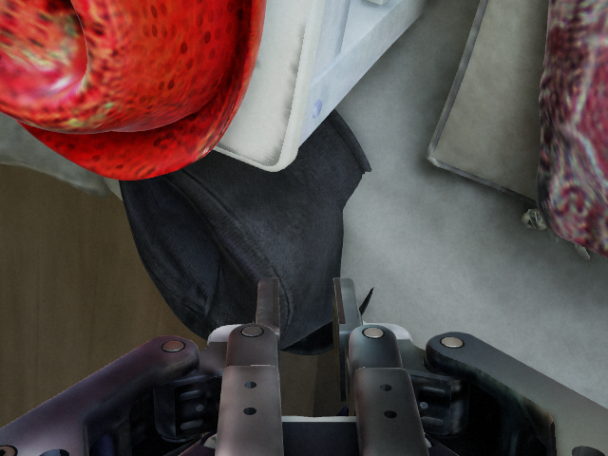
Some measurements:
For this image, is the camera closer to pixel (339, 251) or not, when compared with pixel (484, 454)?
No
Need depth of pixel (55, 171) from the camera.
69.5 centimetres
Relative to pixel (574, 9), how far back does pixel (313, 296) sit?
18.0 centimetres
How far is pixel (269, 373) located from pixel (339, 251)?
39.8 centimetres
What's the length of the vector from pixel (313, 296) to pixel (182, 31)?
30.8 centimetres
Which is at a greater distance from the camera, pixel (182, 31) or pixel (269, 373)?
Pixel (182, 31)
